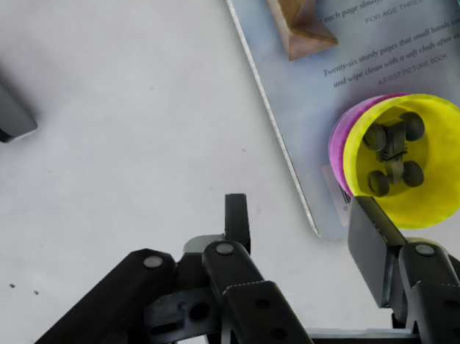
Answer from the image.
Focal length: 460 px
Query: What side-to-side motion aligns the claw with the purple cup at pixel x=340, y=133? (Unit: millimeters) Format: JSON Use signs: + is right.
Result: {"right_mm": 28}
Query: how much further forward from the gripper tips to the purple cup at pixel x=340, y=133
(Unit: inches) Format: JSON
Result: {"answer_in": 2.0}
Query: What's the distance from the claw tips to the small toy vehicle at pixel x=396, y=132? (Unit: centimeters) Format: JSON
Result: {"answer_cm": 7.1}
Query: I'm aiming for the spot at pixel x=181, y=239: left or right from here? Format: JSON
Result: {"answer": "left"}
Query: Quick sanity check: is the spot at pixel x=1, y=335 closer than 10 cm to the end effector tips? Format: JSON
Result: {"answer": false}
